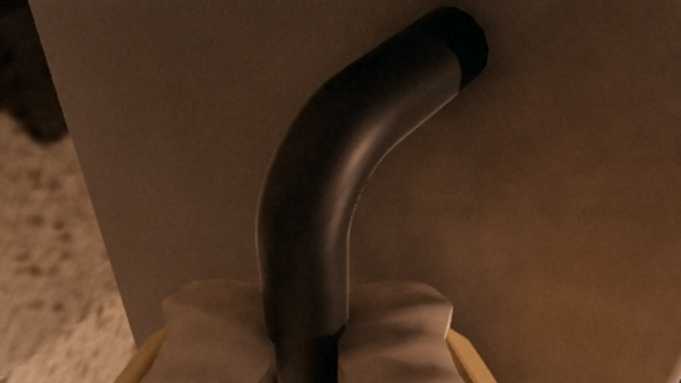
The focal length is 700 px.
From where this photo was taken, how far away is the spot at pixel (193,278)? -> Maybe 0.169 metres.
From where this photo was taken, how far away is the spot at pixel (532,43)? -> Maybe 0.079 metres.
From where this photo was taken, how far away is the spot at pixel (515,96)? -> Maybe 0.084 metres.
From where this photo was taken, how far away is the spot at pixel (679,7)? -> Maybe 0.067 metres.
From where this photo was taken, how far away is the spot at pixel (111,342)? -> Maybe 0.852 metres.
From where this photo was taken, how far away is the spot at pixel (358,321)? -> Maybe 0.082 metres.
